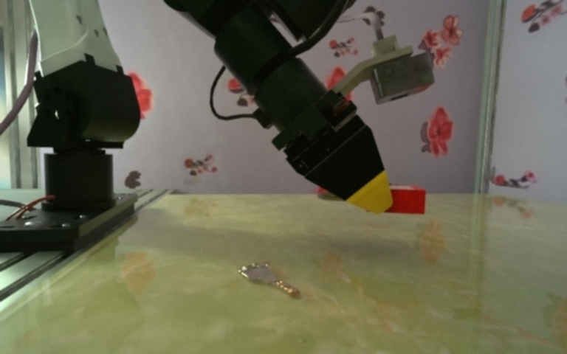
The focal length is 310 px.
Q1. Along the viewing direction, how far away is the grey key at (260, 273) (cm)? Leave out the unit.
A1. 20.8

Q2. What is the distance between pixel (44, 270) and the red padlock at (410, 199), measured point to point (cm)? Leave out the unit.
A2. 28.7

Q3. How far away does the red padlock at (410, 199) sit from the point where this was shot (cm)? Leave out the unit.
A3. 24.7

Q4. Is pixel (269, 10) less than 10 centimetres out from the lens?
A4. No

